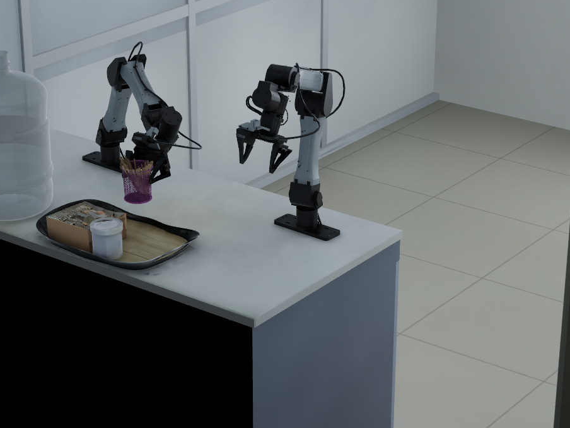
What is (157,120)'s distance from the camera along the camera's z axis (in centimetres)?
457.3

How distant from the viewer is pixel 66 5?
19.446ft

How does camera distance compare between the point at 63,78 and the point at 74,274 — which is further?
the point at 63,78

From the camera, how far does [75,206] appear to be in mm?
4564

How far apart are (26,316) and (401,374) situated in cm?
152.6

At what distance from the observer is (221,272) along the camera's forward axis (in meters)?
4.33

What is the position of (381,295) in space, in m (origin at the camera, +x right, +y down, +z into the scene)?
(0.278, 0.236, 4.594)

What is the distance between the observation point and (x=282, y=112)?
13.895ft

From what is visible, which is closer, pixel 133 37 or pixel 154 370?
pixel 154 370

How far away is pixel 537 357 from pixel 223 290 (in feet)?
6.09

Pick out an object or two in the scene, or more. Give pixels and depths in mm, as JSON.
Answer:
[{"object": "purple mesh cup", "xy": [128, 198], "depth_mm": 4508}, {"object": "white jar", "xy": [113, 249], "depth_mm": 4368}, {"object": "clear water jug", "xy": [7, 184], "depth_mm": 4568}]

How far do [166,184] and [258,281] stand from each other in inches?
29.45

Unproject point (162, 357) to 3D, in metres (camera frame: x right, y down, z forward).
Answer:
(-0.335, 0.392, 4.341)

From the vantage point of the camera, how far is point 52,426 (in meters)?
4.74

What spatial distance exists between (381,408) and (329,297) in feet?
1.82

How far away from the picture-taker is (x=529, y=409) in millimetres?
5370

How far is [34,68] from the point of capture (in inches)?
230.35

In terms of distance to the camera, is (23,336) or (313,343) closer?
(313,343)
